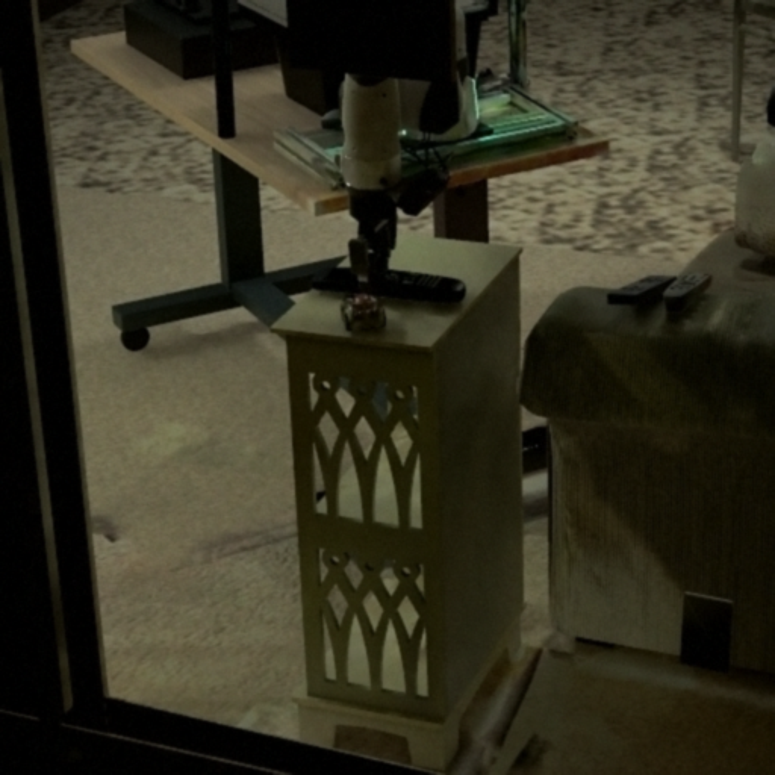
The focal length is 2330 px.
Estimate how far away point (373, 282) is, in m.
3.57
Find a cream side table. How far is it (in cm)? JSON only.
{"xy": [439, 516], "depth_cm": 355.1}
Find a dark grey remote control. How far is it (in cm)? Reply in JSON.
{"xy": [622, 297], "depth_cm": 362.7}
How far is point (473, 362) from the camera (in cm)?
360.8
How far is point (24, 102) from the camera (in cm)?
341.0
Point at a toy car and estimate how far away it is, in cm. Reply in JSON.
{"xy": [367, 312], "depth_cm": 346.7}
